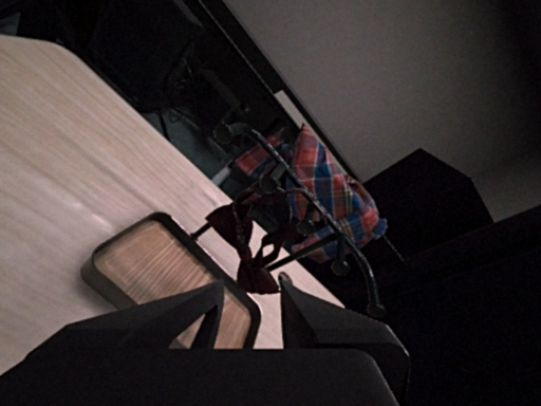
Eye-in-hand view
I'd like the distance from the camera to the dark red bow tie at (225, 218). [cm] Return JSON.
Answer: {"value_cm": 21.1}
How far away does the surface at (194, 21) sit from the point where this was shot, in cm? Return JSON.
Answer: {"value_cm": 115.9}
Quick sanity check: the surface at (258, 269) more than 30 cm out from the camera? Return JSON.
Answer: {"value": false}
